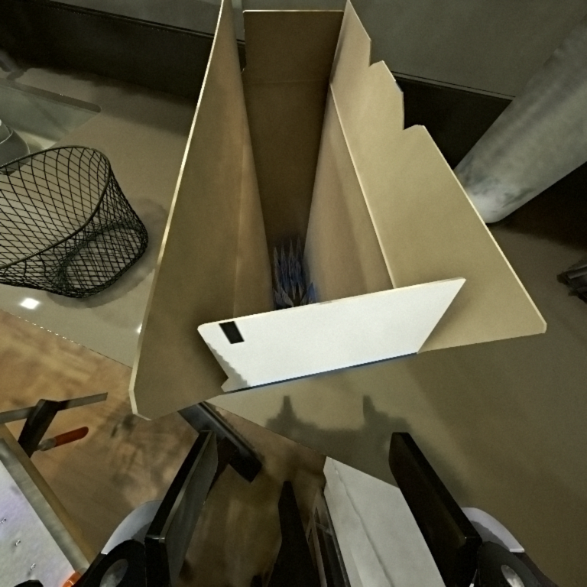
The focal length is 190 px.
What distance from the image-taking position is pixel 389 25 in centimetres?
31.4

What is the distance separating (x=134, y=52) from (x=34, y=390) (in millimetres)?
1622

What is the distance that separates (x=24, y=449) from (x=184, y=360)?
64.0 centimetres

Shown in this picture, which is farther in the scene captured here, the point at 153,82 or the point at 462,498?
the point at 153,82

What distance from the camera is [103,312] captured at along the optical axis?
0.274m

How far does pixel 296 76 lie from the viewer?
0.113m

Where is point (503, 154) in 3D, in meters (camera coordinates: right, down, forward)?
(0.302, -0.200, 0.267)

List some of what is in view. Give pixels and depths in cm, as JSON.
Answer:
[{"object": "black wire basket", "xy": [101, 289], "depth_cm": 28.5}]

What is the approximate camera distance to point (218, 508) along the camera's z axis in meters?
0.863

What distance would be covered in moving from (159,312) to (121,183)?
1.727ft

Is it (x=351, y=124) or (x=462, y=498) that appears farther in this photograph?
(x=462, y=498)

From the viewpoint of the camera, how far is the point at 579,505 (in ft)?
0.687

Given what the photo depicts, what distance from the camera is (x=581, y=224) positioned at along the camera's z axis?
1.222ft

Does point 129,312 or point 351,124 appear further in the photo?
point 129,312

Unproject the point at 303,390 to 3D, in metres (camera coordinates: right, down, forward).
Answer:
(0.014, 0.128, 0.244)

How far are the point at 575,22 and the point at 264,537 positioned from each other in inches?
65.62

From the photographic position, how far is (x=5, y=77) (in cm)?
50.8

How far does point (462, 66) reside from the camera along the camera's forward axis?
0.323m
